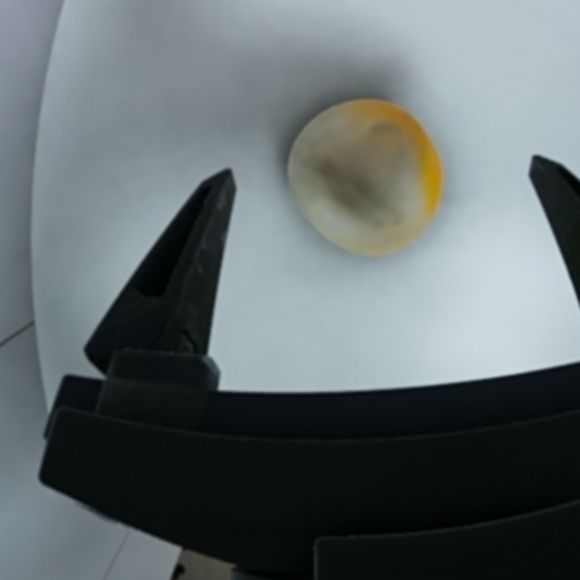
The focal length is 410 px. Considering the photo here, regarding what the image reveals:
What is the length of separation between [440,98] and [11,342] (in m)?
0.296

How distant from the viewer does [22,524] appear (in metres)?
0.252

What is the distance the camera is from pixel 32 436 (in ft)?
0.879

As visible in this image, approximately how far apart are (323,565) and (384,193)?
142mm

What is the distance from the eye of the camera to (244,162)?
192mm

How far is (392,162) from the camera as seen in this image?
14.2cm

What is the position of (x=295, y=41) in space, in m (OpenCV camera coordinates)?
(0.000, -0.116, 0.166)

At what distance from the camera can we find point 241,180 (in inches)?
7.69

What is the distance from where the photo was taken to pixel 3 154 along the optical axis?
0.599 feet

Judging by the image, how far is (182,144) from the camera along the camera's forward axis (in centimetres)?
19.3

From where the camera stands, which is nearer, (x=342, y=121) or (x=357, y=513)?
(x=357, y=513)

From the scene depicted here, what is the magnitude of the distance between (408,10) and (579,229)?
13.9cm

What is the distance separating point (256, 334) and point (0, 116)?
186 millimetres

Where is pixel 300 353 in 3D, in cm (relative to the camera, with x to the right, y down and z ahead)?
(0.5, 3.5, 22.6)

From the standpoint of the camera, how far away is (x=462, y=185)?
7.08 inches

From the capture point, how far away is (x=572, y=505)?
0.084 feet

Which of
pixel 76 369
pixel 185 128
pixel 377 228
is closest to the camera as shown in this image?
pixel 377 228

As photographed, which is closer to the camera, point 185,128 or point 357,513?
point 357,513

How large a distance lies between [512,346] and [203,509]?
0.214 m

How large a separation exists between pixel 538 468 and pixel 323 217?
141mm

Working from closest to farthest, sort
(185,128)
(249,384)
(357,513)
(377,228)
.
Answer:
(357,513)
(377,228)
(185,128)
(249,384)

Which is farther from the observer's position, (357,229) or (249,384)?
(249,384)

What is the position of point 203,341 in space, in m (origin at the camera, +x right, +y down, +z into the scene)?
(-0.020, 0.012, 0.095)
